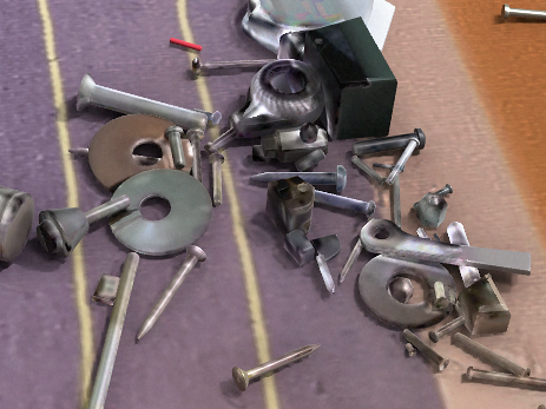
Please determine how far apart the silver bolt at [125, 106] and pixel [340, 401] are.
~11.4 centimetres
How far is the silver bolt at [125, 106] from me, looking through this camera?
About 36.4 centimetres from the camera.
Does the dark rectangular block at [363, 77] lie beyond 20 centimetres of the camera? Write 1 for yes and 0 for no.
1
Which has the lower depth value, pixel [340, 401] or pixel [296, 132]?
Pixel [340, 401], it seems.
Distance of the metal fastener at [188, 265] relative to pixel [467, 43]?
The distance is about 13.5 centimetres.
What's nearer the camera in this picture, pixel [175, 332] or pixel [407, 79]?
Looks like pixel [175, 332].
I want to know how far the brown washer at [111, 144] is from the camera.
The depth is 35.3 centimetres.
